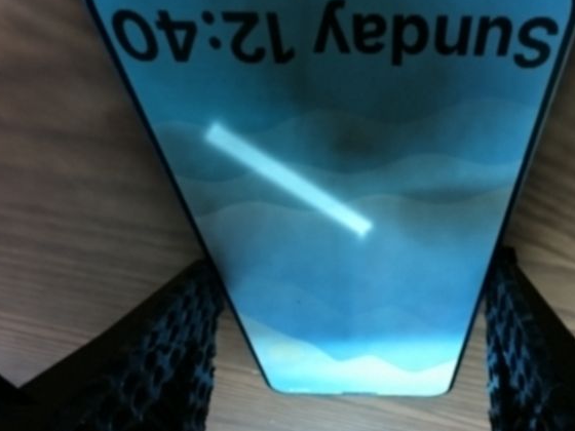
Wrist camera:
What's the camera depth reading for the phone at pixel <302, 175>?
8.2 cm or so.
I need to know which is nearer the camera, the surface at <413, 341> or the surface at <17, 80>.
Going with the surface at <17, 80>.
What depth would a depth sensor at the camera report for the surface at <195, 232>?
The surface at <195, 232> sits about 10.1 cm away.
